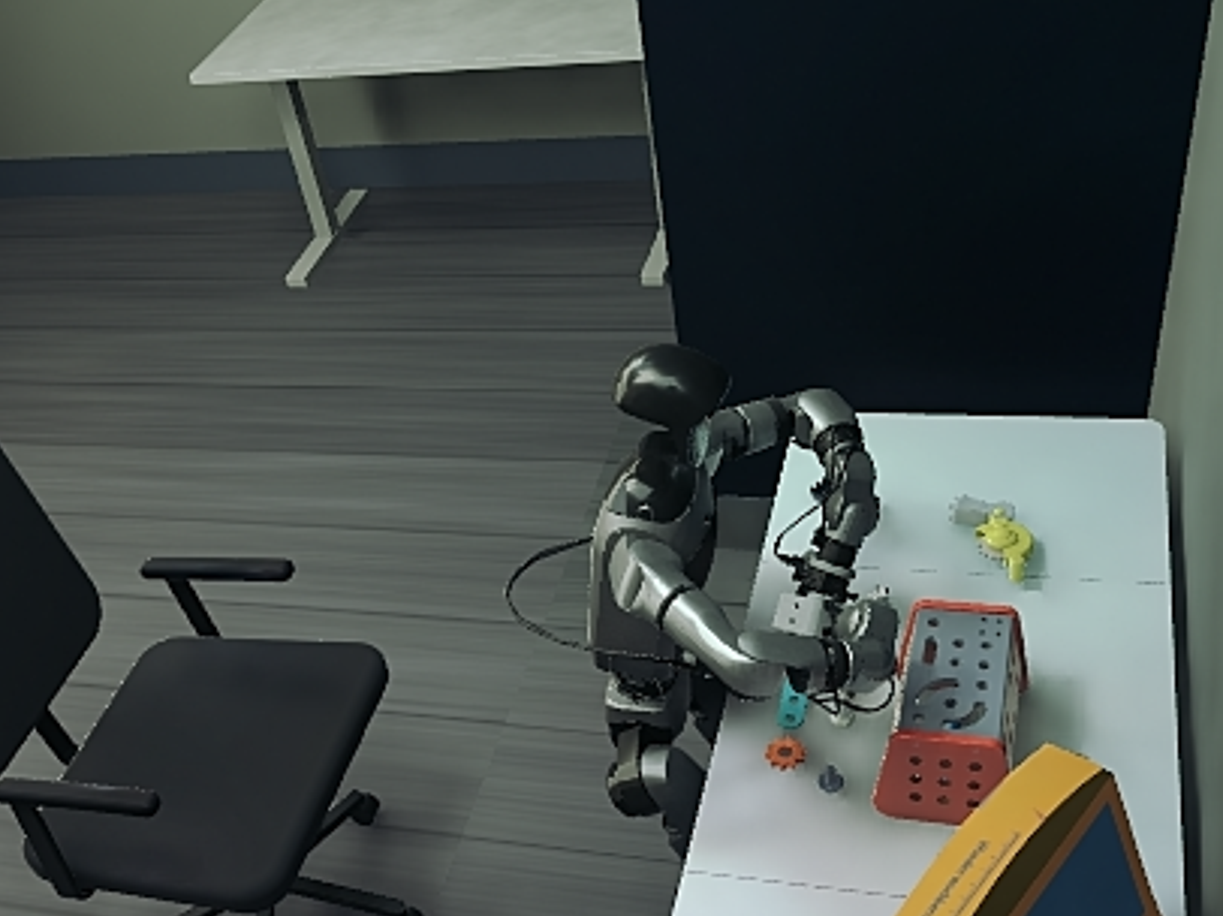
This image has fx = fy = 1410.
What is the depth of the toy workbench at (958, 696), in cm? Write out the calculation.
Physical size ≈ 29.2 cm
Endpoints: (936, 822), (976, 602)
Apparent size = √((976 - 936)² + (822 - 602)²) = 224 px
Depth = focal length × physical size / apparent size = 1410 × 29.2 / 224 = 183.8 cm
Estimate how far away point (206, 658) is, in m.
2.618
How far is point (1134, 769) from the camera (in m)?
1.818
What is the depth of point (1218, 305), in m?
1.938
